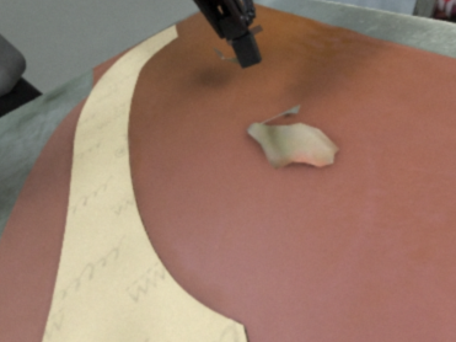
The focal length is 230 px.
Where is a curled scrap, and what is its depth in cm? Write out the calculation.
Pixel: (289, 144)
Edges: (268, 161), (313, 127)
Size in pixels = √((313 - 268)² + (161 - 127)²) = 56 px
True size ≈ 4.0 cm
Distance = focal length × true size / size in pixels = 230 × 4.0 / 56 = 16.4 cm
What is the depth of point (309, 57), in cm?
24.3
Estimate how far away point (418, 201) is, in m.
0.127
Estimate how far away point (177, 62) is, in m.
0.327
